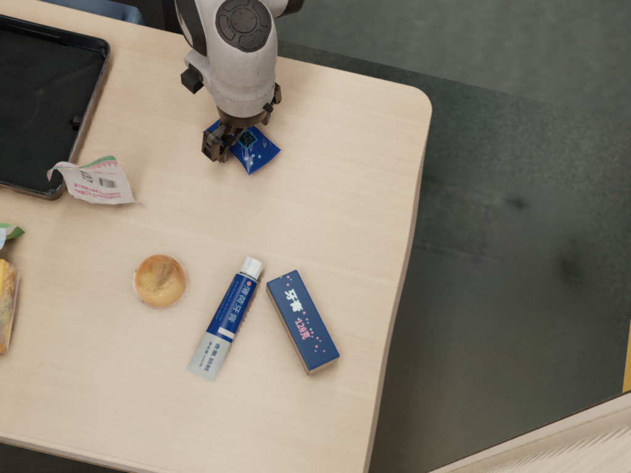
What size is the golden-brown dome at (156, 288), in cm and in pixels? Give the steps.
Real size ≈ 8.3 cm
Edges: (148, 306), (173, 257)
Size in pixels = √((173 - 148)² + (306 - 257)²) = 55 px
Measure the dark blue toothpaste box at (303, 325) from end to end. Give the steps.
Real size ≈ 14.6 cm
Edges: (279, 277), (324, 367)
Size in pixels = √((324 - 279)² + (367 - 277)²) = 101 px
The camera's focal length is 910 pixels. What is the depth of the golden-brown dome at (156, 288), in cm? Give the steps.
Depth = focal length × real size / size in pixels = 910 × 8.3 / 55 = 137.3 cm
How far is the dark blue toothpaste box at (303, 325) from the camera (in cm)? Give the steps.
Depth = focal length × real size / size in pixels = 910 × 14.6 / 101 = 131.5 cm
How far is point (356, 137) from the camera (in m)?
1.45
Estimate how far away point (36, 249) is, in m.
1.35
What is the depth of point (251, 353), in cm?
132.2
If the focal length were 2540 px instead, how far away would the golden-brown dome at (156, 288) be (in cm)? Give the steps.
Depth = focal length × real size / size in pixels = 2540 × 8.3 / 55 = 383.3 cm
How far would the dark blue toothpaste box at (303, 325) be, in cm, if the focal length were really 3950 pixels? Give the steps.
Depth = focal length × real size / size in pixels = 3950 × 14.6 / 101 = 571.0 cm
